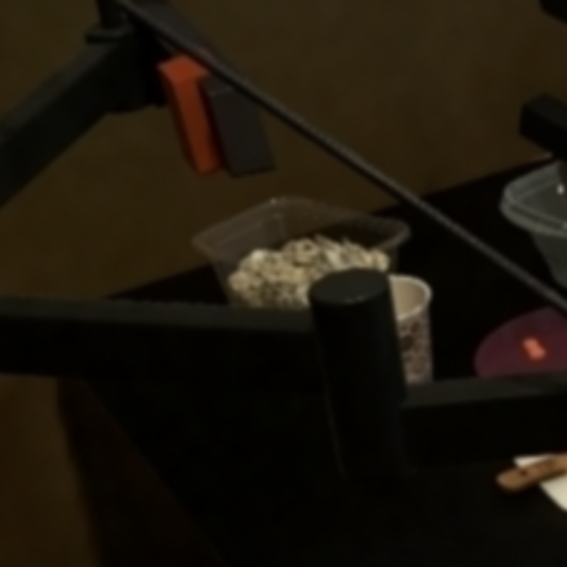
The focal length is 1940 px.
what depth is the spot at pixel (425, 276) at
Use metres. Round it.
=> About 1.8 m
Which is the more faraway one, the spot at pixel (478, 433) or the spot at pixel (323, 11)?
=> The spot at pixel (323, 11)
distance from camera to the spot at pixel (308, 8) in metres? Round it.
=> About 1.9 m
Estimate depth: the spot at pixel (88, 148). Use metres. Round it.
=> About 1.9 m
